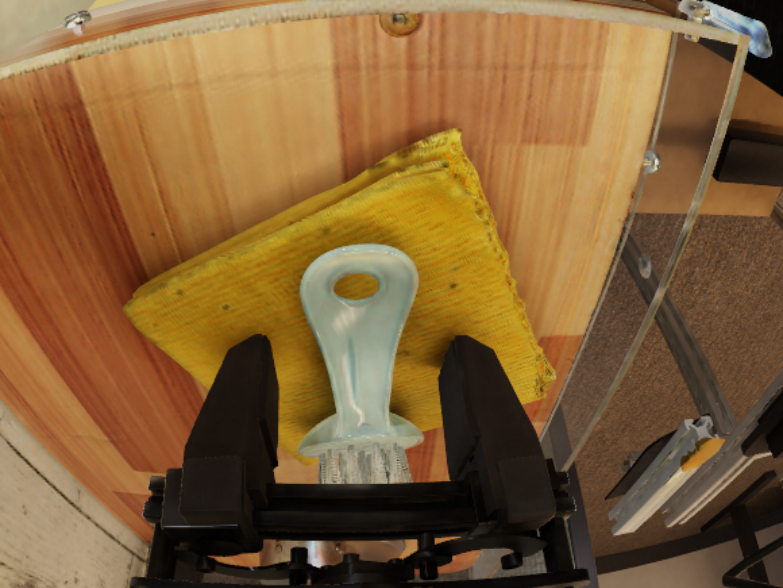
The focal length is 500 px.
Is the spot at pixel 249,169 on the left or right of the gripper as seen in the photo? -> left
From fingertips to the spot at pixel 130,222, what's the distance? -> 72 millimetres
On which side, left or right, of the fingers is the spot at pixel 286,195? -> left
